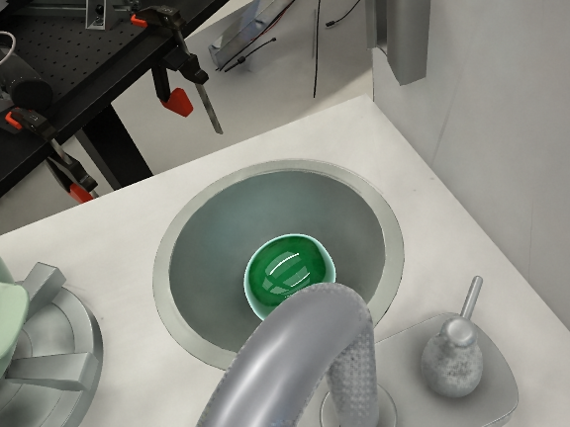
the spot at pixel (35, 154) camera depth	0.659 m
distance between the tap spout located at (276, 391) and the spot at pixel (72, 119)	0.676 m
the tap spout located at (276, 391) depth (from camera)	0.101 m
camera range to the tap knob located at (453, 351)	0.204 m
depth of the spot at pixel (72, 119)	0.687 m
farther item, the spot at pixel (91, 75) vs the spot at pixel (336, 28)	The spot at pixel (336, 28)
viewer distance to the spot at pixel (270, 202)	0.384 m
